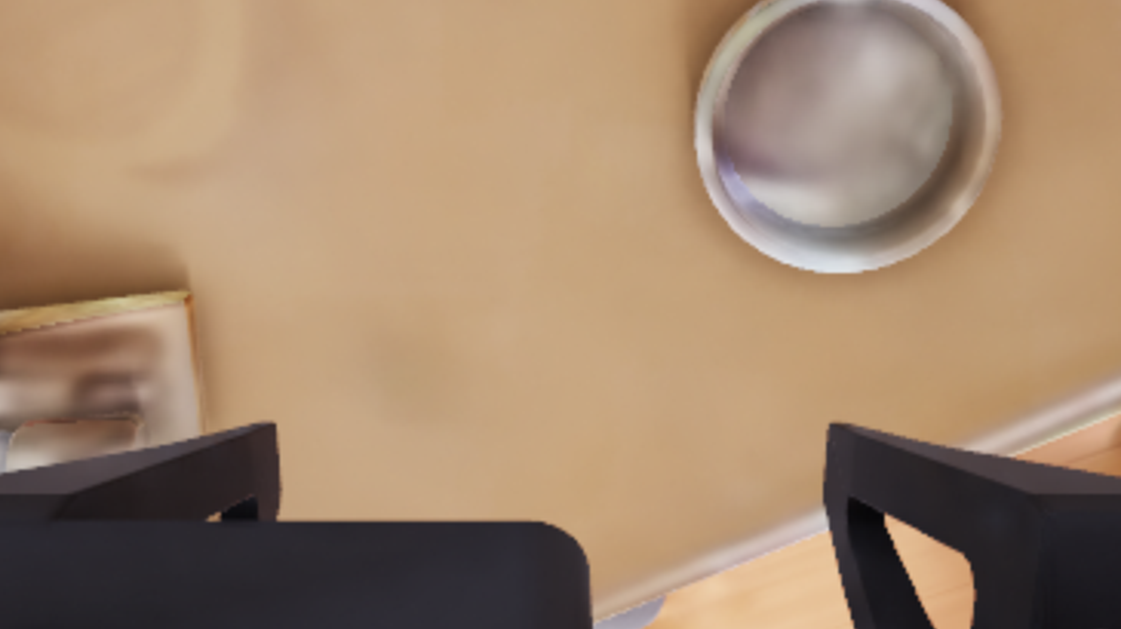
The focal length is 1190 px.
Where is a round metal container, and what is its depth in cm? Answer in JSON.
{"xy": [830, 142], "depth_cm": 33.6}
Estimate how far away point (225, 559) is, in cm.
11.0
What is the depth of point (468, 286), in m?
0.36
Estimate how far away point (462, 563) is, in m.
0.11
